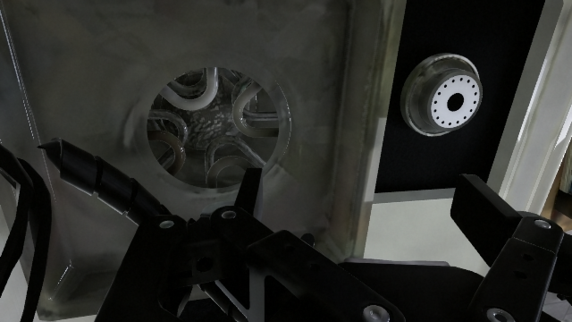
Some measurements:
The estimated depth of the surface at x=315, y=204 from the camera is 26.5cm.
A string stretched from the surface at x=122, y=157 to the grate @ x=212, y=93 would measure 6.7cm.
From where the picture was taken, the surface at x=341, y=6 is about 21.0cm away.
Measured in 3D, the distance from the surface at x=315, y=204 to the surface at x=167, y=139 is 11.5cm.
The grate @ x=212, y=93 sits 21.8cm from the camera.
